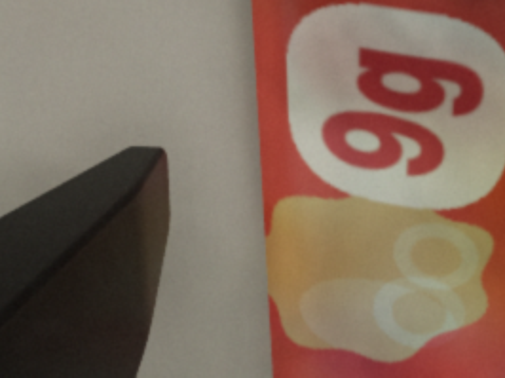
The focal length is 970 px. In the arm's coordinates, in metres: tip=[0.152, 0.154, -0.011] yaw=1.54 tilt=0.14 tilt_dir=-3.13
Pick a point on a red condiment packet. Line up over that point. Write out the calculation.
Red condiment packet: pixel (401, 200)
Going straight down, the gripper lands at: (417, 165)
Offset right in the picture ≈ -0.002 m
Offset up in the picture ≈ -0.005 m
Picture right, in the arm's axes = (cos(yaw), sin(yaw)) = (cos(1.54), sin(1.54)) = (0.031, 1.000)
Picture up, in the arm's axes = (-sin(yaw), cos(yaw)) = (-1.000, 0.031)
Move = offset right * picture right + offset up * picture up = -0.002 * (0.031, 1.000) + (-0.005) * (-1.000, 0.031) = (0.005, -0.002) m
New position = tip + move = (0.152, 0.154) + (0.005, -0.002) = (0.157, 0.152) m
Length of the move = sqrt(0.005^2 + (-0.002)^2) = 0.005 m
Lined up already (within 0.02 m)? 0.005 < 0.02, so yes
